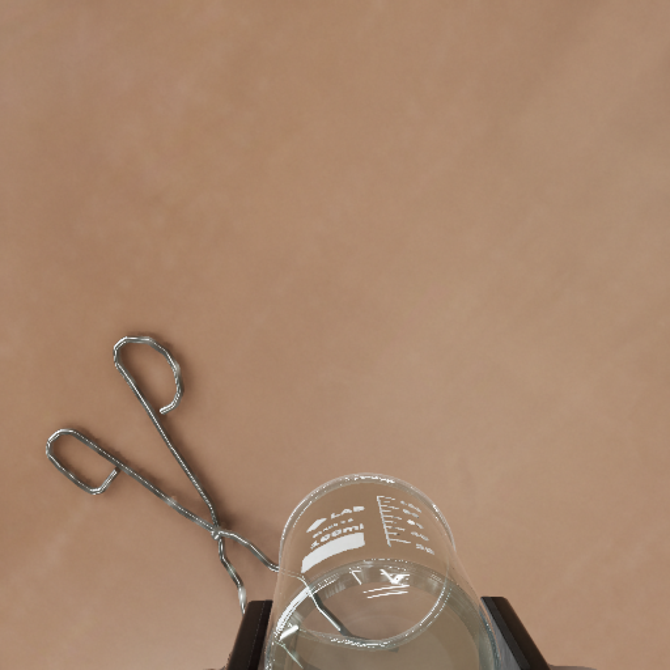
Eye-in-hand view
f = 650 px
How far away does the spot at pixel (x=198, y=399) sit from the point where this was shot, in metres?
Around 0.364 meters.

How far away does the spot at pixel (x=658, y=367) sit from the point where this was shot, in metres?
Around 0.297 meters.

How far away does the spot at pixel (x=589, y=649) sit from the point where this was shot, in metres?
Around 0.343 meters.

How far away does the spot at pixel (x=202, y=607) sit from the point where this was shot, in metres?
Around 0.403 meters.

How far away does the spot at pixel (x=145, y=412) sit from the point where this was shot, in metres?
Around 0.376 meters.

